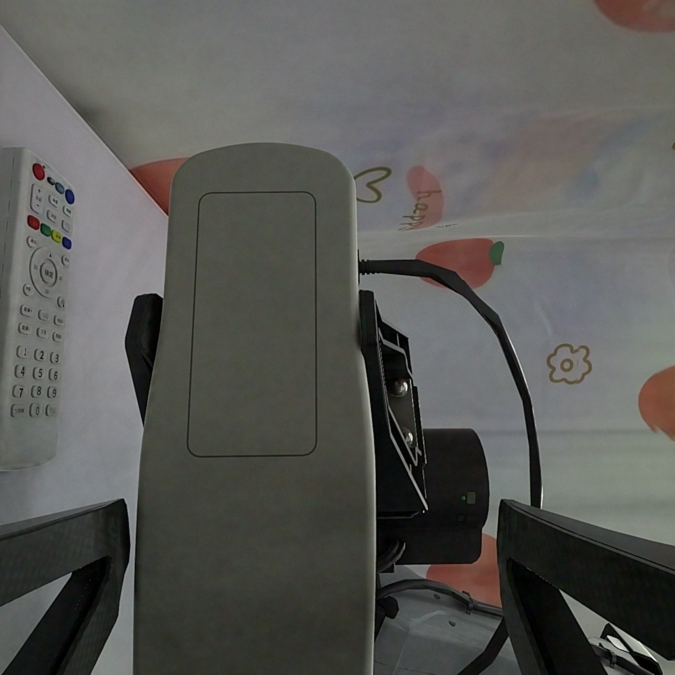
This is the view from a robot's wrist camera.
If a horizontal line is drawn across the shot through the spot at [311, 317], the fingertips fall below it.
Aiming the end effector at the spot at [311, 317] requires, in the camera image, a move up.
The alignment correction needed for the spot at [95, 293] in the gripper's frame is 0.188m left and 0.033m up.
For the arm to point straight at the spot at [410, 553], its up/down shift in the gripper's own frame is 0.103m down.
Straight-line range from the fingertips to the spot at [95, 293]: 0.328m.
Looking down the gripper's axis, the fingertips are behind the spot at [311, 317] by 0.012m.
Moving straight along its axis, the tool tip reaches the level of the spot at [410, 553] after 0.137m.
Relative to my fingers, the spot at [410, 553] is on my right.
